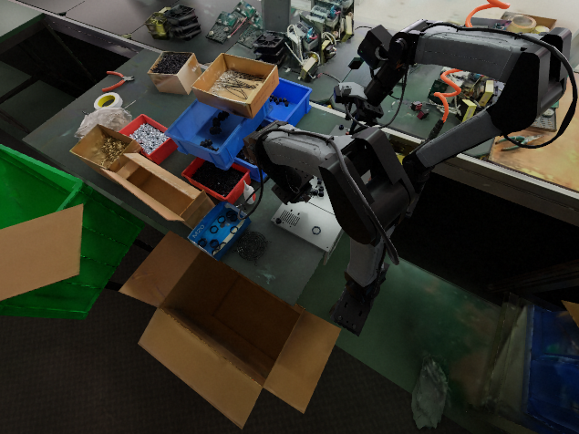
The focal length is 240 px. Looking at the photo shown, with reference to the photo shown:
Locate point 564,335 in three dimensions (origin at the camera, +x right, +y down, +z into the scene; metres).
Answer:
(1.162, 0.501, 0.990)

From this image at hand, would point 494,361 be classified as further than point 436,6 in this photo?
No

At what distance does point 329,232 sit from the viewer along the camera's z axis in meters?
0.705

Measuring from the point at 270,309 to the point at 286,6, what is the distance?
144.7 cm

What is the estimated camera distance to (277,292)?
0.649 metres

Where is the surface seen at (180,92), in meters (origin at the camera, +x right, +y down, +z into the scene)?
(-0.479, -0.547, 1.045)

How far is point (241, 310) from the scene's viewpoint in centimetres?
135.3

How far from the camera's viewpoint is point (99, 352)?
4.309 ft

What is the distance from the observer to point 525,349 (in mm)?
1068

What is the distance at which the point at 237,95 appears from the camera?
0.760 m

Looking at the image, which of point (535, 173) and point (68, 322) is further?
point (68, 322)

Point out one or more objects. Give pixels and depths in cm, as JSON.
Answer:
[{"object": "bag", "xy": [437, 368], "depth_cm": 114.7}, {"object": "open cardboard box", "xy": [202, 310], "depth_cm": 122.0}, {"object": "green circuit board", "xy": [228, 20], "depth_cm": 120.4}]

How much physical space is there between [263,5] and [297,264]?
1.115 m

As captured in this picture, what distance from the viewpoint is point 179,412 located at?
3.830 feet

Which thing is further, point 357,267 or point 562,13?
point 562,13

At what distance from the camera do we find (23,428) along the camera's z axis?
1.184 metres

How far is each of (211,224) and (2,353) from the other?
169.6 centimetres

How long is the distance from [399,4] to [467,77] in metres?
0.818
